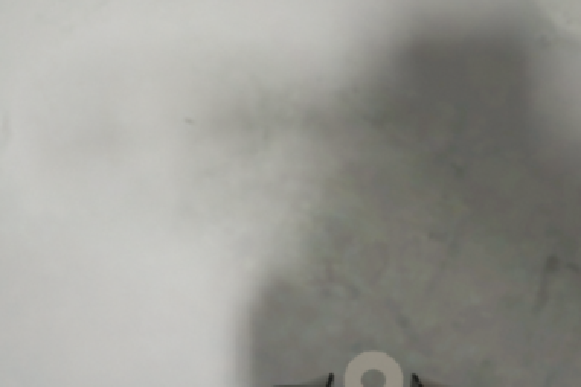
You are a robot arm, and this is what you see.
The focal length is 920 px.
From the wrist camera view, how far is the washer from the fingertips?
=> 0.9 cm
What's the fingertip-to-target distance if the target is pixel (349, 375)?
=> 0.9 cm
